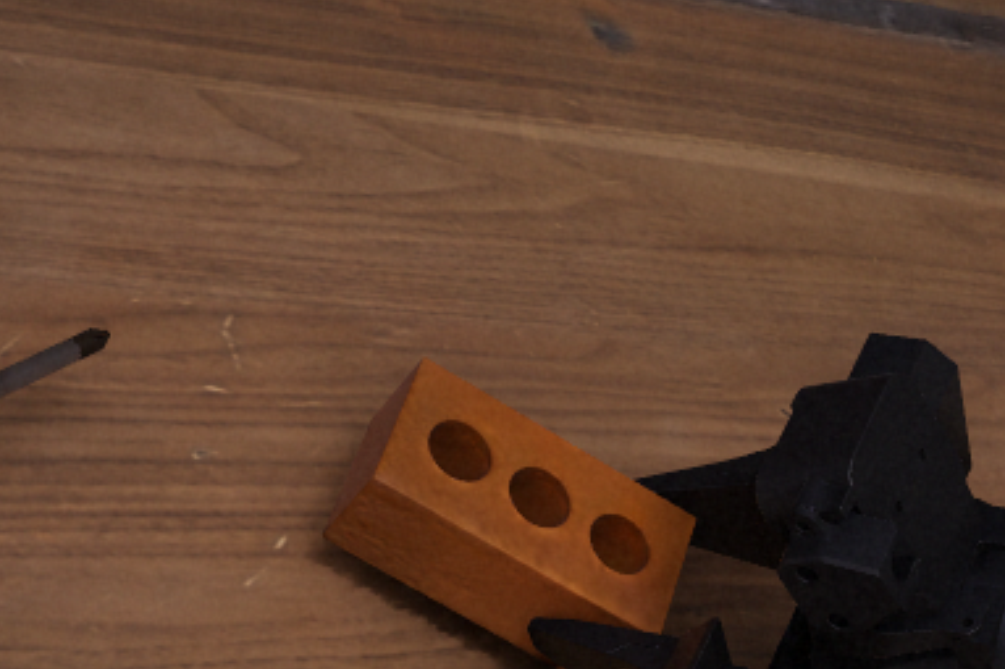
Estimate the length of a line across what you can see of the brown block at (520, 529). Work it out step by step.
True span ~ 10.4 cm
Opposite edges: (362, 440), (666, 611)
Span in pixels = sqrt((666 - 362)**2 + (611 - 440)**2) = 349 px
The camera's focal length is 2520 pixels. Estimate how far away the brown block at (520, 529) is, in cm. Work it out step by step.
Depth = focal length * true span / span in pixels = 2520 * 10.4 / 349 = 75.1 cm
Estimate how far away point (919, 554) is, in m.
0.684
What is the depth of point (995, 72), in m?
1.053
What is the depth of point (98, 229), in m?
0.772
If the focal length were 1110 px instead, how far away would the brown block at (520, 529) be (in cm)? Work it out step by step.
Depth = focal length * true span / span in pixels = 1110 * 10.4 / 349 = 33.1 cm
